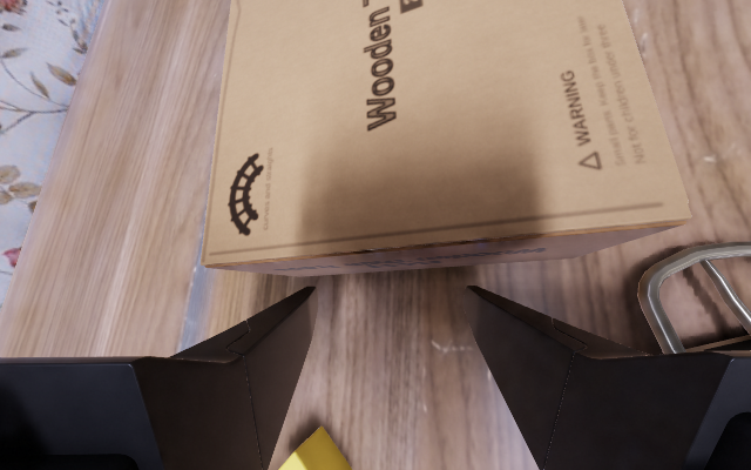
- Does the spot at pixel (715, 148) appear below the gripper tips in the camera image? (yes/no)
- no
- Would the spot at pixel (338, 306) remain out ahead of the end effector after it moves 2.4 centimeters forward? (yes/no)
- yes
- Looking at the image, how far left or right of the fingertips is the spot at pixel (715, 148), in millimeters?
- right: 141 millimeters
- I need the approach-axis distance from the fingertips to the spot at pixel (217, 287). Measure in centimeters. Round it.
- 7 centimeters
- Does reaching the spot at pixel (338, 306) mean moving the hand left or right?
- left
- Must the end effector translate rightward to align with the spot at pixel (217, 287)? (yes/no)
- no
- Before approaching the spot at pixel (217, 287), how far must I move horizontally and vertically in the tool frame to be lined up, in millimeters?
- left: 116 millimeters; down: 30 millimeters
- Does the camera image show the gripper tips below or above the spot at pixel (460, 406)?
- above
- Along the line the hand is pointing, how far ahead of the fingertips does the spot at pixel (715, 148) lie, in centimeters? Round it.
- 2 centimeters
